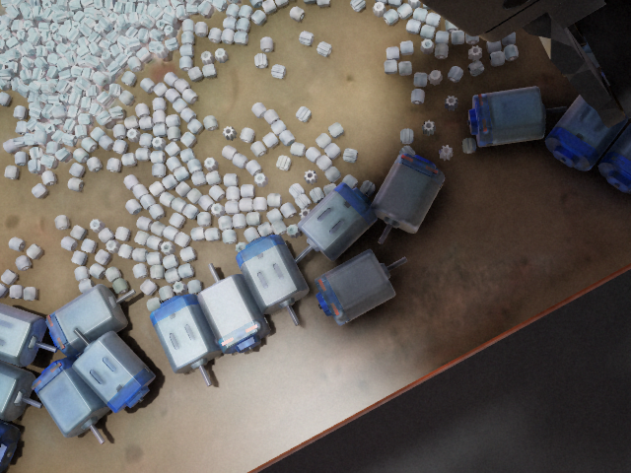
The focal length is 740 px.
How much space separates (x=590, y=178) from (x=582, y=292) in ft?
0.140

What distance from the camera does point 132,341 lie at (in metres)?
0.289

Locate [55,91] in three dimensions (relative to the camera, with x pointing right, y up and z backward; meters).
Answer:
(-0.109, 0.061, -0.313)

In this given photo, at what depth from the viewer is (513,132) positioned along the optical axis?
0.272 m

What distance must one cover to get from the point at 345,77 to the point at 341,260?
0.249 feet

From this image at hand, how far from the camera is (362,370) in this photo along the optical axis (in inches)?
10.76

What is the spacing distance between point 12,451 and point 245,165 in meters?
0.141

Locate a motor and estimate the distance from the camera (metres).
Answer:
[270, 281], 0.271 metres

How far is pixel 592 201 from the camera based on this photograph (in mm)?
275

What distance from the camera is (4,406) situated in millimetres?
276

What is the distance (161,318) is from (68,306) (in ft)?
0.122

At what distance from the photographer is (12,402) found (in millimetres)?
279

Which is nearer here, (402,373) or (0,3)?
(402,373)

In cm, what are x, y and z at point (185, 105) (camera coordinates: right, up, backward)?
(-5.3, 5.4, -30.5)

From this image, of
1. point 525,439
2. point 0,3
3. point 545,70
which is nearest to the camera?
point 545,70

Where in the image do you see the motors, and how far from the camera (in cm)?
(90, 323), 27.7 cm

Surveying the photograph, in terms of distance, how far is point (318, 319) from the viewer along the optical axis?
28.0cm

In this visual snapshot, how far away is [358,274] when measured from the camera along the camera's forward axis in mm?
266

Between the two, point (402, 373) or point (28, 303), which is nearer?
point (402, 373)
